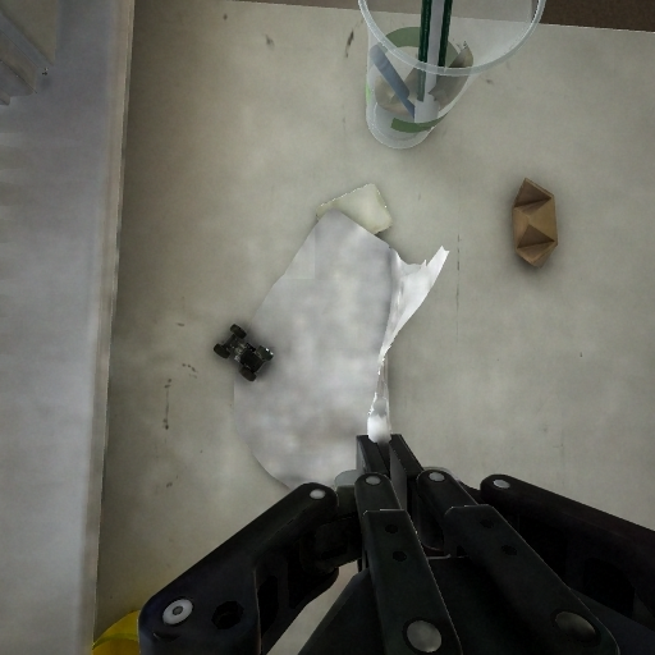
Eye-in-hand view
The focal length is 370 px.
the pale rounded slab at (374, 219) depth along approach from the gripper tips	5.1 inches
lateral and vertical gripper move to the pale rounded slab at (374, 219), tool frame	Right by 0.9 inches, up by 5.0 inches
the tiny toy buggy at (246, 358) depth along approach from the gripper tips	4.2 inches
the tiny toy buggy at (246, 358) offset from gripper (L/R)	Left by 2.9 inches
